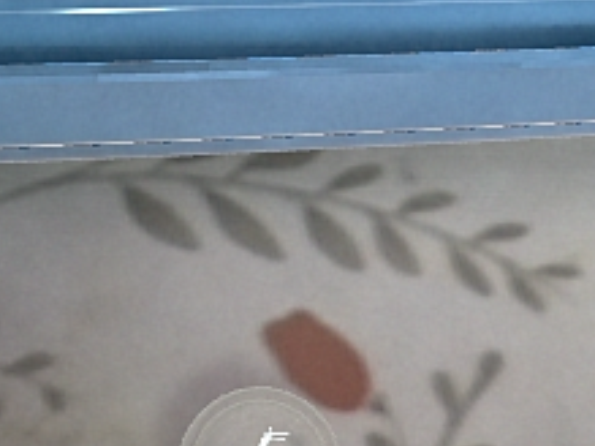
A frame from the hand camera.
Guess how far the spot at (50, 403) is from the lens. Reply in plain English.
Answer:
It's roughly 143 millimeters from the lens.
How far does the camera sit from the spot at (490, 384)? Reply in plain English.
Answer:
Roughly 152 millimeters from the viewpoint.
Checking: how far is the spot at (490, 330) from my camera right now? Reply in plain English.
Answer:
About 154 millimeters.
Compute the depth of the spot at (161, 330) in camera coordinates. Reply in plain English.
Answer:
The spot at (161, 330) sits about 148 millimeters away.
